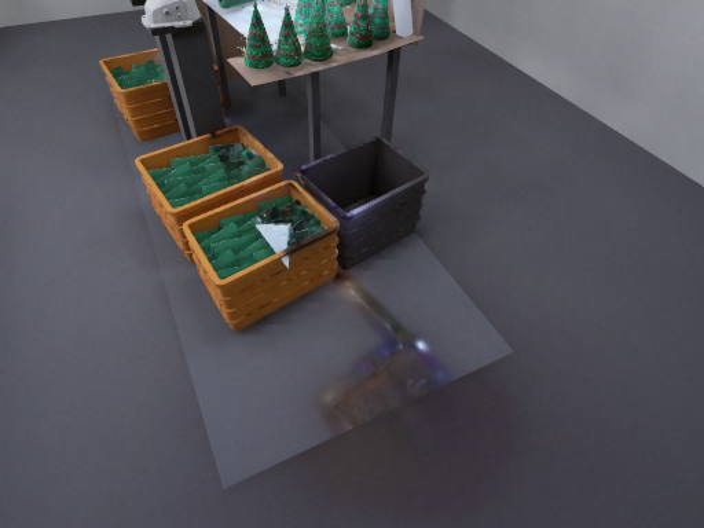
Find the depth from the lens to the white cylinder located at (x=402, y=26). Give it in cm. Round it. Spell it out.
One hundred seventy-seven centimetres.
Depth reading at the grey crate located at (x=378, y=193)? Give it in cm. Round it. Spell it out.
Two hundred twenty-five centimetres.
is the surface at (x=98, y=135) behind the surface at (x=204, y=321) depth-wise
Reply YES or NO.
YES.
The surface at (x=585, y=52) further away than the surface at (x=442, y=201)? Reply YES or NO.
YES.
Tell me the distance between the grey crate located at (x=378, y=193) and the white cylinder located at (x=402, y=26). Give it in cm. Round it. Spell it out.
Seventy-five centimetres.
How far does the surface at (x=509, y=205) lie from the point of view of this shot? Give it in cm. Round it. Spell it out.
Two hundred twenty-nine centimetres.
